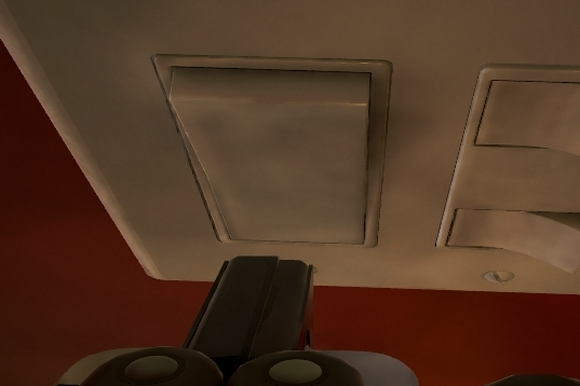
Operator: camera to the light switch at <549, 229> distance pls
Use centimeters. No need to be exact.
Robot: About 15 centimeters
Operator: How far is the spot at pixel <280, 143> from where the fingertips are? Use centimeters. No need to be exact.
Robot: About 3 centimeters
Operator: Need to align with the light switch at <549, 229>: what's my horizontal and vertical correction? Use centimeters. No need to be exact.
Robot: Right: 5 centimeters; up: 0 centimeters
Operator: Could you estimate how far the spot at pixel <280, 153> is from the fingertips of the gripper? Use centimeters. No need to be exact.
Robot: About 3 centimeters
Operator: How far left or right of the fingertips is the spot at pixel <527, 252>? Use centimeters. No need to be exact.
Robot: Right: 5 centimeters
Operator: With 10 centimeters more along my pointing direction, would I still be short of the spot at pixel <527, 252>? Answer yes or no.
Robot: No
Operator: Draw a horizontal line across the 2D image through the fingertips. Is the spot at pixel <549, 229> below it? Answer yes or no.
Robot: No
